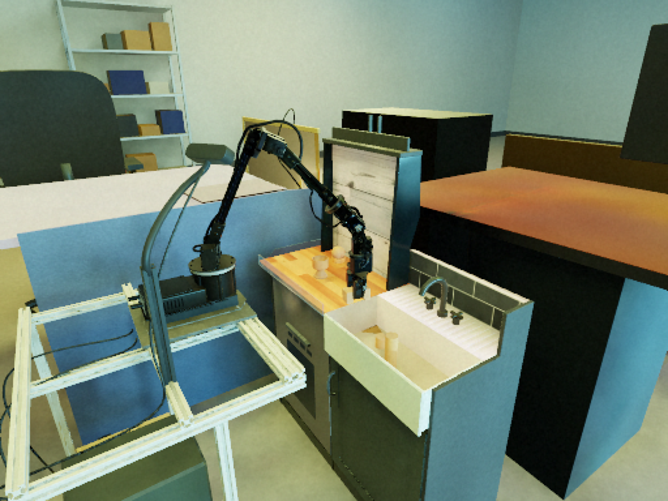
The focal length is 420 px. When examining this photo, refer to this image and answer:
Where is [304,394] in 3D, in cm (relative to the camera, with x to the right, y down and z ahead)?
(-9.0, 44.4, 129.1)

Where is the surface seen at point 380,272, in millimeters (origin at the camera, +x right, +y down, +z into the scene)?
(134, 62, 1217)

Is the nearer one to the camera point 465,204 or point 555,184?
point 465,204

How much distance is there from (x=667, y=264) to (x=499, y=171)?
937 millimetres

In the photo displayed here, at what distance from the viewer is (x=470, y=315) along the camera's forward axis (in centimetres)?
100.4

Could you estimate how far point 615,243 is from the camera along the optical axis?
0.959 meters

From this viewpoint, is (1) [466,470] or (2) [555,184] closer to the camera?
(1) [466,470]

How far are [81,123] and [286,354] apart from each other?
1.548 meters

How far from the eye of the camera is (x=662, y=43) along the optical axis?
109.5cm

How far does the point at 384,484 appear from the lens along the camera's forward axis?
3.265 ft

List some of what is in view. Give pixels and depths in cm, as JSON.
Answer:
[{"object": "tall wooden post", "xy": [392, 358], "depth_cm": 94.2}]

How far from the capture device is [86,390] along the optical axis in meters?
1.266

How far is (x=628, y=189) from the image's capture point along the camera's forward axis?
1.417 metres

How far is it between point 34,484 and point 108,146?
1.620 meters

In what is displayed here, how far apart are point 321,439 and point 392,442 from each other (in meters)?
0.395

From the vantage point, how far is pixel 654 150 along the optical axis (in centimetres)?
115.9

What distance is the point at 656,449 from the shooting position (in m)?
1.296

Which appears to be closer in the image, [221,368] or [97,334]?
[97,334]
